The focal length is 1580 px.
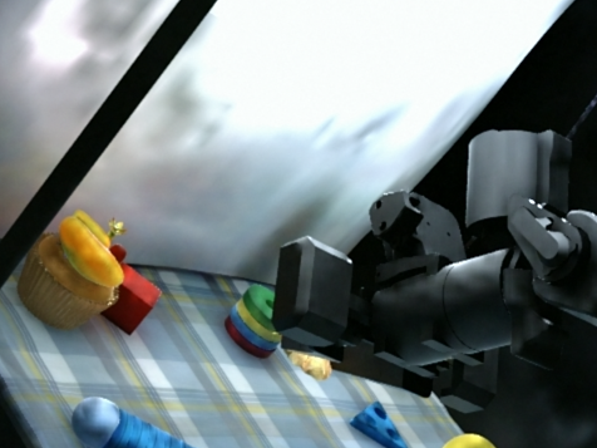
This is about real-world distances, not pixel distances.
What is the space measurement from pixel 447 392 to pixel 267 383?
159 mm

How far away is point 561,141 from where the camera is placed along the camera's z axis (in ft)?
3.208

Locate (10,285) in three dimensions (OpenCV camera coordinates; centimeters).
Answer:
(-18.8, 4.0, 103.3)

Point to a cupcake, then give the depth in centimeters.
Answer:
(65,267), 101.0 centimeters

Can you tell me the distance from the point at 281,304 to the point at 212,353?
0.176 meters

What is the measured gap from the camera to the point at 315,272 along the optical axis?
3.213 ft

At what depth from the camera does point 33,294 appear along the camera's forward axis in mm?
1017

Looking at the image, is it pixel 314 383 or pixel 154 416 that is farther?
pixel 314 383

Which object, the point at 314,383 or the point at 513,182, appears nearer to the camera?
the point at 513,182

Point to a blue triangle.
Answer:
(383, 433)

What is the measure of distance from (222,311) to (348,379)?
0.405ft

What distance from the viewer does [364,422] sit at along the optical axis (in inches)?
47.07

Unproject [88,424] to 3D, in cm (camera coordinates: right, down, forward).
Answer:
(-12.5, 11.9, 93.5)

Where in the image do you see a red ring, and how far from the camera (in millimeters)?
(252, 348), 1175 millimeters

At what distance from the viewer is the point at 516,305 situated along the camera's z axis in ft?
3.057

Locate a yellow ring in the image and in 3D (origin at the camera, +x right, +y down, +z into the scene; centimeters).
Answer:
(276, 336), at (-1.6, 8.4, 117.5)

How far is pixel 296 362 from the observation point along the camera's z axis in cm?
107.7

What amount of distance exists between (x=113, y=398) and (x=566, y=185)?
0.316 m

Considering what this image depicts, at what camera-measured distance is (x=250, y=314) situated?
1170 millimetres

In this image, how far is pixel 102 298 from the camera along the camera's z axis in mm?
1023

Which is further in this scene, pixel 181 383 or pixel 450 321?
pixel 181 383
